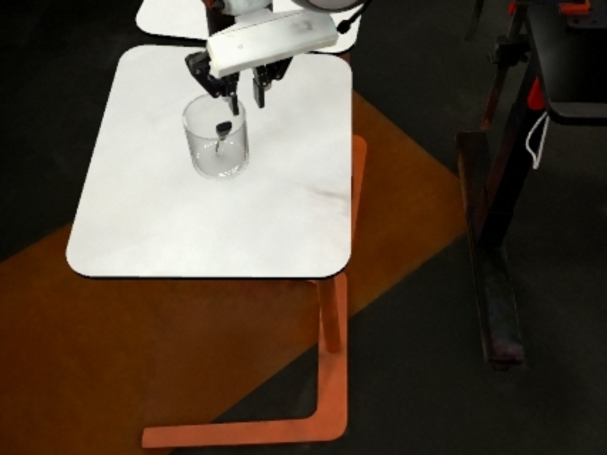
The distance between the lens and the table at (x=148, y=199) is three feet.
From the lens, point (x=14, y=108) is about six feet away.
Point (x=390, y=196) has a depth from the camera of six feet.
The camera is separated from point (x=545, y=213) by six feet.
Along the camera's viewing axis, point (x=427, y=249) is five feet out.
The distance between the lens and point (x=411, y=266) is five feet.
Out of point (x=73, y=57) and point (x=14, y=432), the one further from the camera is point (x=73, y=57).
